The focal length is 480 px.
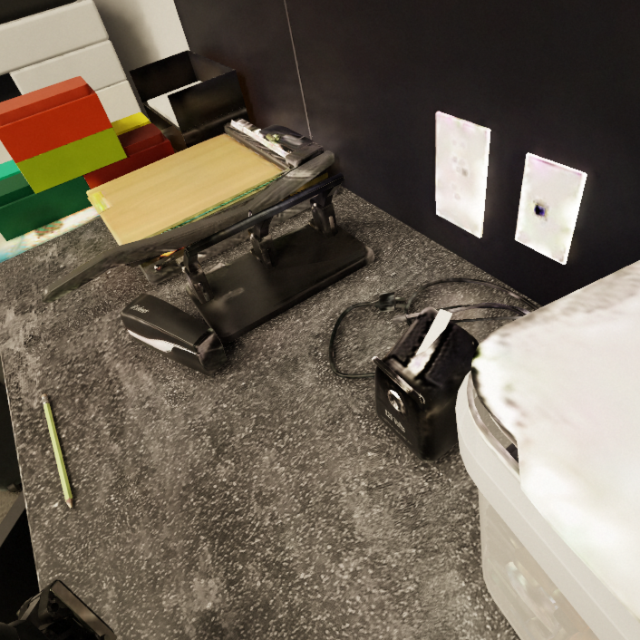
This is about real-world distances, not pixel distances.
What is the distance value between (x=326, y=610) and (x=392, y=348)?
0.232 m

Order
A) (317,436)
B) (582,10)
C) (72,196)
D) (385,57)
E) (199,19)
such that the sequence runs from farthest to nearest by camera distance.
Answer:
(199,19), (72,196), (385,57), (317,436), (582,10)

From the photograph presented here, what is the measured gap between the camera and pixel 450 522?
0.437 m

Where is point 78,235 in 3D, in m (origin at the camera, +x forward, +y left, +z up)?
(0.925, 0.467, 0.164)

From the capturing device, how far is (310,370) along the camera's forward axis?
1.934 ft

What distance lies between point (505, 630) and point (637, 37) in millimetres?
466

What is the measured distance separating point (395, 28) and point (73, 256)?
0.662 metres

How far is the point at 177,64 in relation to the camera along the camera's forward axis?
117.1 centimetres

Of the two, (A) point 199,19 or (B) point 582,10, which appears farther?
(A) point 199,19

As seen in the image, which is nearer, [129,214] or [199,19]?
[129,214]

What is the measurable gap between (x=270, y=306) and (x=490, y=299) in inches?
11.52

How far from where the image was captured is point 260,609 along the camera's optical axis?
0.415 m

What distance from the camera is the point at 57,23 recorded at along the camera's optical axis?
124.8cm

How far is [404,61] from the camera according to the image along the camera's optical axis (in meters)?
0.585

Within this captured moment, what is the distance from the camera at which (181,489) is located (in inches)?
19.93

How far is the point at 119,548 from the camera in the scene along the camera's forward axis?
473 millimetres

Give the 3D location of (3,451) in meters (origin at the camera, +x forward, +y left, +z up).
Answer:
(1.472, 0.966, -0.402)
